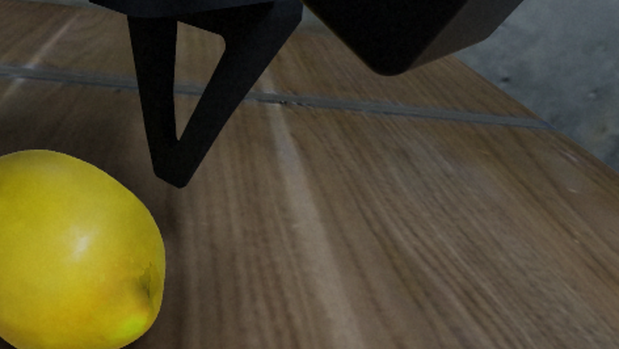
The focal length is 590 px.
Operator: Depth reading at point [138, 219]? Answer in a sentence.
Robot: Seen from the camera, point [138, 219] lies at a depth of 16.2 cm.
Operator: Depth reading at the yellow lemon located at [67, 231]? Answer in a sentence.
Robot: Seen from the camera, the yellow lemon located at [67, 231] lies at a depth of 14.6 cm.
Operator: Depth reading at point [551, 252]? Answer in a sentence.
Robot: Seen from the camera, point [551, 252] lies at a depth of 29.3 cm.
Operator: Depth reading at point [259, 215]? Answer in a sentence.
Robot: Seen from the camera, point [259, 215] lies at a depth of 27.1 cm.
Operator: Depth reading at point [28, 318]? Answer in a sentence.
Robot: Seen from the camera, point [28, 318] lies at a depth of 14.4 cm.
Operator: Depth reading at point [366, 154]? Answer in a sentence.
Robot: Seen from the camera, point [366, 154] lies at a depth of 35.9 cm.
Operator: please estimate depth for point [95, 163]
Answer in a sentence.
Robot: Seen from the camera, point [95, 163] lies at a depth of 28.5 cm.
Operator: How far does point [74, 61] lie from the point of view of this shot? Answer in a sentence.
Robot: From the viewpoint of this photo, point [74, 61] is 41.9 cm away.
